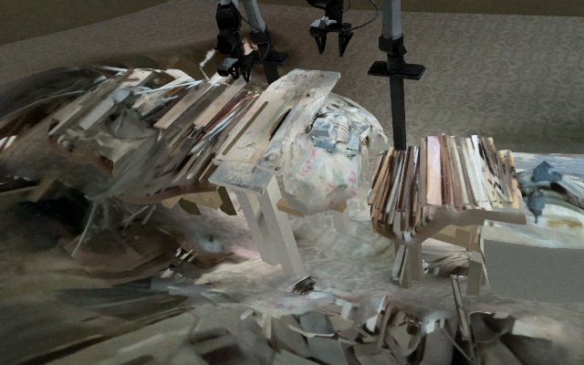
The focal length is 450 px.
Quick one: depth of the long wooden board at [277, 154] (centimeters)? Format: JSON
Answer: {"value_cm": 151}
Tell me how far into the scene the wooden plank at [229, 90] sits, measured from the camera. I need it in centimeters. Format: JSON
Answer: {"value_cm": 174}
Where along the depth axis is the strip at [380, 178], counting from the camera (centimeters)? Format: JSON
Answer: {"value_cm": 164}
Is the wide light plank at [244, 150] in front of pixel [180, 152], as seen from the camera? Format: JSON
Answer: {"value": true}
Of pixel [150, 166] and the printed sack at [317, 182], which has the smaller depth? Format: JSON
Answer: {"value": "printed sack at [317, 182]"}
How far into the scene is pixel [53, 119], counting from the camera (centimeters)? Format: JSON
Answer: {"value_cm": 184}
